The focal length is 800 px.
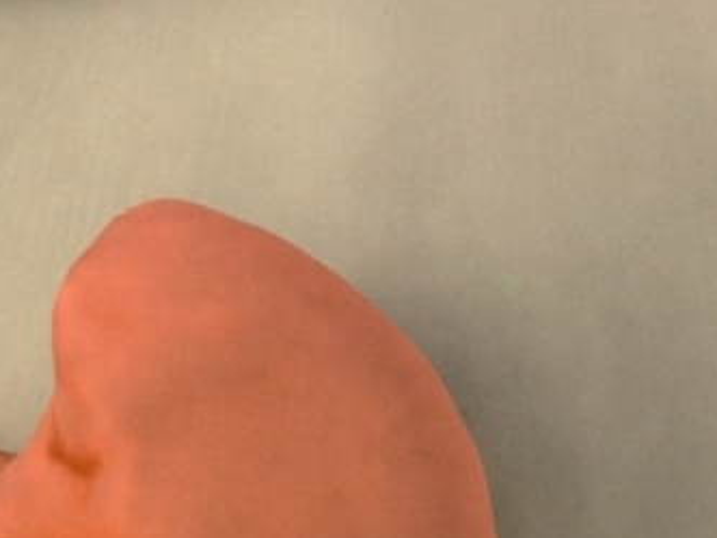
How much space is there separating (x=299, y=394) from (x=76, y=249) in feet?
0.417

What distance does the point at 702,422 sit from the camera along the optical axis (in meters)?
0.172

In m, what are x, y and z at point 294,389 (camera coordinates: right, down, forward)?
(-0.009, 0.017, 0.108)

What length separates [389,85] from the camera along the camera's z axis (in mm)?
229

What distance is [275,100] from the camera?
23.1cm

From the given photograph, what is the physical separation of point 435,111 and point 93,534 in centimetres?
15.1

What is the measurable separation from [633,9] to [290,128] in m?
0.102

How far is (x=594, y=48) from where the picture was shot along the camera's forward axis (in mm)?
227

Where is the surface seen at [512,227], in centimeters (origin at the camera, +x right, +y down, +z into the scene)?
(3.7, -1.0, 20.1)

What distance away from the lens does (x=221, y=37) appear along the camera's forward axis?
24.7 centimetres

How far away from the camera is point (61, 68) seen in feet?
0.818

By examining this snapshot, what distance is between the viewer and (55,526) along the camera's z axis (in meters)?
0.114

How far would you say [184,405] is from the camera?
105 millimetres

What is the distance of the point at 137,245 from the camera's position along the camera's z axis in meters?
0.110

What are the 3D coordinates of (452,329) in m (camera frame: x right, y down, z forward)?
(0.021, 0.014, 0.189)
